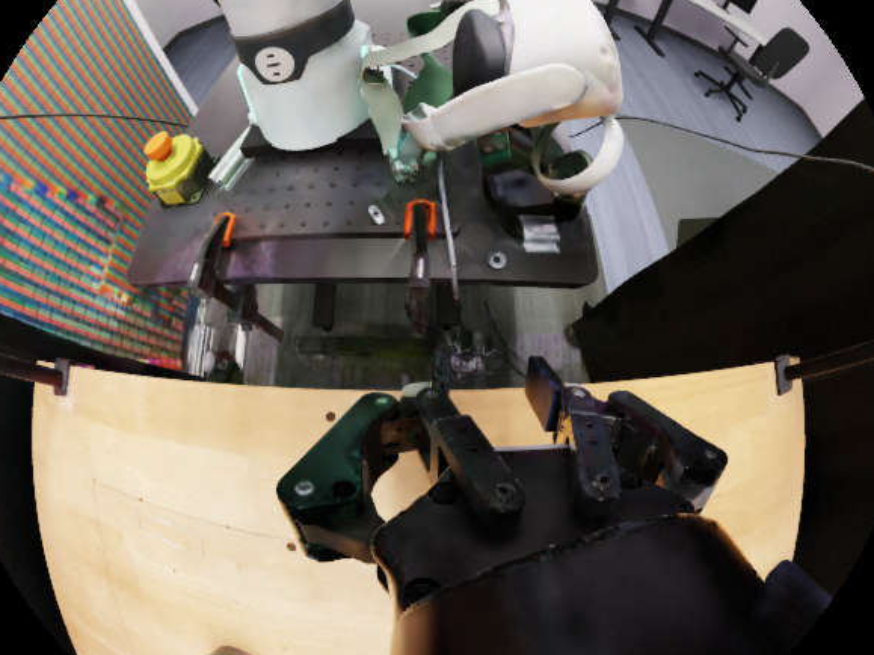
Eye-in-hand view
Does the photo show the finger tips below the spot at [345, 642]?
No.
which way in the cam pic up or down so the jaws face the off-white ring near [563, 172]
Needs to go up.
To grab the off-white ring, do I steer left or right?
Right, as far as I can tell.
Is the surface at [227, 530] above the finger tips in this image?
No.
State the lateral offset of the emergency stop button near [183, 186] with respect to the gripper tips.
34.5 cm to the left, more or less.
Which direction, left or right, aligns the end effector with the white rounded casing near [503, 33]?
The answer is right.
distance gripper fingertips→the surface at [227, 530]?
Something like 29.3 cm.
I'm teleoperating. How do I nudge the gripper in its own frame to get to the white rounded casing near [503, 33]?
In the end effector's own frame, reaching the white rounded casing near [503, 33] takes a move of 1.9 cm to the right, 20.4 cm up and 4.9 cm forward.
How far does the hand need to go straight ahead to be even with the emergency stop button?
Around 21.7 cm to go.
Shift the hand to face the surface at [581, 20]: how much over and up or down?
Slide 6.9 cm to the right and 21.8 cm up.
